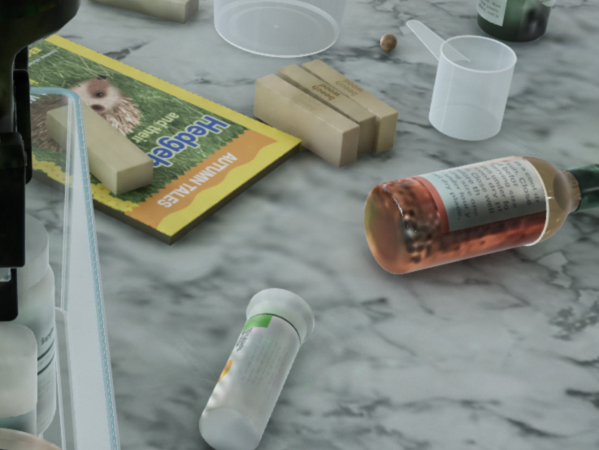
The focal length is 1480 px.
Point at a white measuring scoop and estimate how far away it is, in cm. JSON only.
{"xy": [471, 62], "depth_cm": 92.6}
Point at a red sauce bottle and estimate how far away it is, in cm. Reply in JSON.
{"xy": [403, 217], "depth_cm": 76.4}
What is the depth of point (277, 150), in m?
0.870
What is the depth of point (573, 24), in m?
1.047
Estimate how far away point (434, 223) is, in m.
0.767
